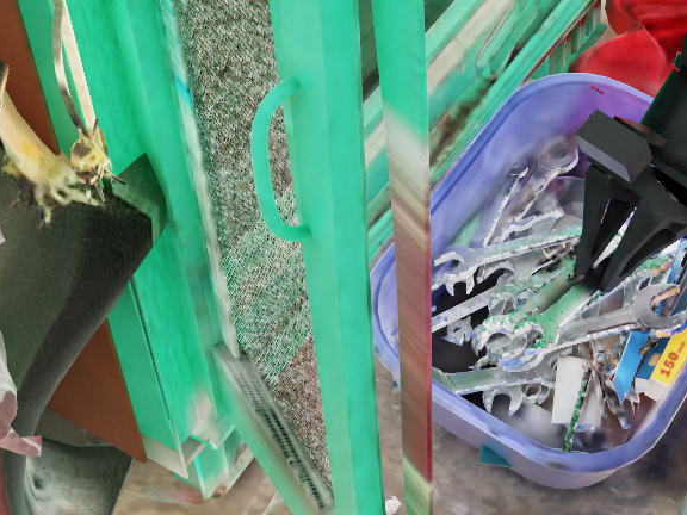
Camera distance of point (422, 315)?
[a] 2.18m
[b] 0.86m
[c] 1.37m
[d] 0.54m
b
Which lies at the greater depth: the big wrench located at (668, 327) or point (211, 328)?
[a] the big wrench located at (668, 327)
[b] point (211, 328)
a
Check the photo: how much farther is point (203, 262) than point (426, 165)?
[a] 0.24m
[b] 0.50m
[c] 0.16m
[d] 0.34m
d
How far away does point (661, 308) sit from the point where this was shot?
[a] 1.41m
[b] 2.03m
a
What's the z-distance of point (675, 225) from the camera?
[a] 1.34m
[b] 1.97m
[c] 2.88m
a
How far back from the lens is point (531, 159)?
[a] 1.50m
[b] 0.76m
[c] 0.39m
a
